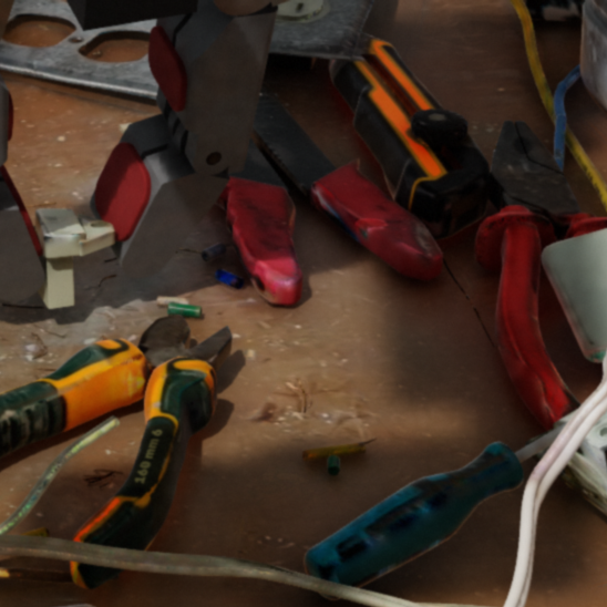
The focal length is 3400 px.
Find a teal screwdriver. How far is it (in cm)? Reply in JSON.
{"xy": [433, 496], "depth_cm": 109.2}
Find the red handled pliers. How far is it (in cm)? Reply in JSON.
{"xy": [530, 171], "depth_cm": 130.5}
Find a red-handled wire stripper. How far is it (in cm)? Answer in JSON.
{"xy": [411, 254], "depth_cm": 126.8}
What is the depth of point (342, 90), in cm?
139.5
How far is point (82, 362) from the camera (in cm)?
117.3
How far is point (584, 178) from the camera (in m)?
1.346
